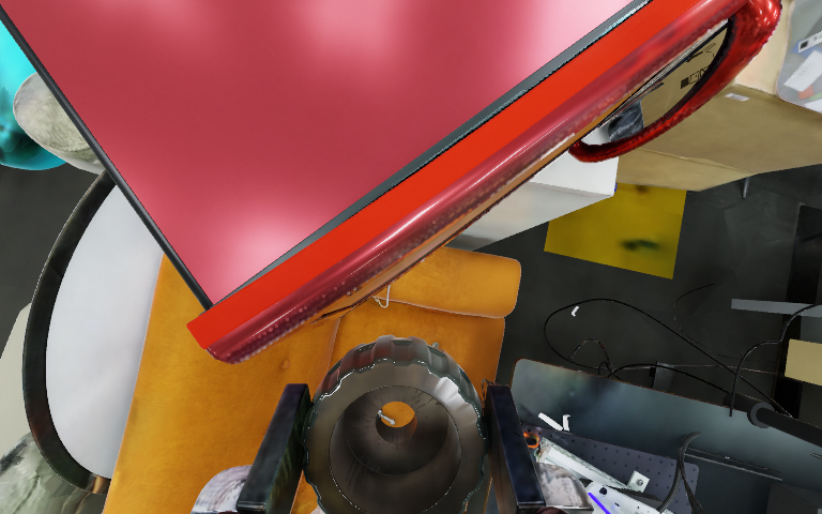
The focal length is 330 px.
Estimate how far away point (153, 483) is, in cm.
65.0
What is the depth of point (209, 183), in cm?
16.0
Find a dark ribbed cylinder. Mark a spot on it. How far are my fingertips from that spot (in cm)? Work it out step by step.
Where the fingertips would meet: at (397, 392), depth ≈ 12.0 cm
Dark ribbed cylinder: at (409, 372), depth ≈ 10.0 cm
Ahead = object depth − fingertip depth = 10.0 − 12.0 = -2.0 cm
Right of the fingertips ≈ 0.5 cm
Down from the fingertips ≈ -1.4 cm
Total distance = √(ahead² + right² + down²) = √((-2.0)² + 0.5² + (-1.4)²) = 2.5 cm
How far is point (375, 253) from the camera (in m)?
0.157
